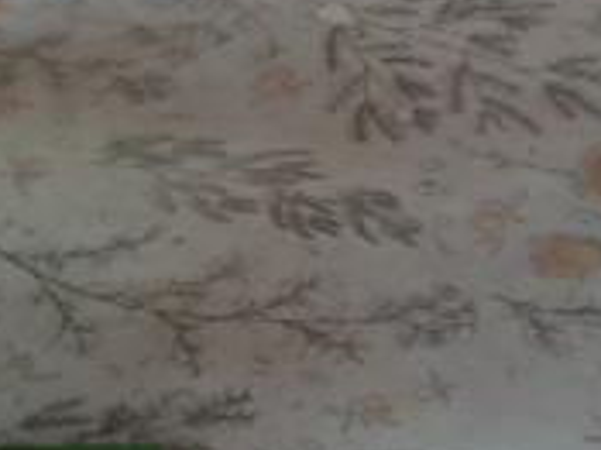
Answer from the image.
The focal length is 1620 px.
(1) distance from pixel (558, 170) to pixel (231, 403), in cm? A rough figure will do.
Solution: 12 cm.
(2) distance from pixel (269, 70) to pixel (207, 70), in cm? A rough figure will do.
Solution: 2 cm.
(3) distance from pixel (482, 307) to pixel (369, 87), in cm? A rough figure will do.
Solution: 11 cm.
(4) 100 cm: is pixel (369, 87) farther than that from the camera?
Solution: No.
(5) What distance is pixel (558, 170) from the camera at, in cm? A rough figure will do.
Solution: 45 cm.
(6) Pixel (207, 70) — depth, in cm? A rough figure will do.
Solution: 52 cm.
